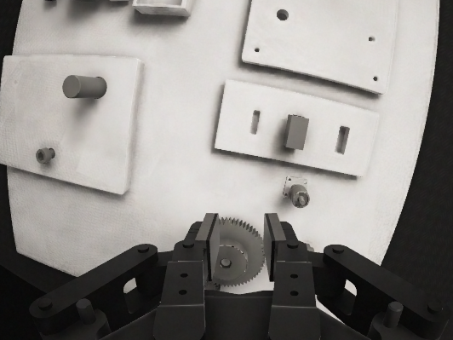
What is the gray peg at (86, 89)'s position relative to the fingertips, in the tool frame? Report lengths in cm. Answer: 10.3 cm left, 8.4 cm up and 2.8 cm forward
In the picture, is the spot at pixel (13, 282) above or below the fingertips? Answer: below
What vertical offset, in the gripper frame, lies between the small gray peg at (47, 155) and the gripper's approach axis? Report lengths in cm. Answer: 3.7 cm up
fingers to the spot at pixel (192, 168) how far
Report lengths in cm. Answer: 8.1 cm
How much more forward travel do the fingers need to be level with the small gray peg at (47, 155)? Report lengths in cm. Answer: 4.5 cm
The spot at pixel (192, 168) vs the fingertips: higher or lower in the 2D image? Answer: higher
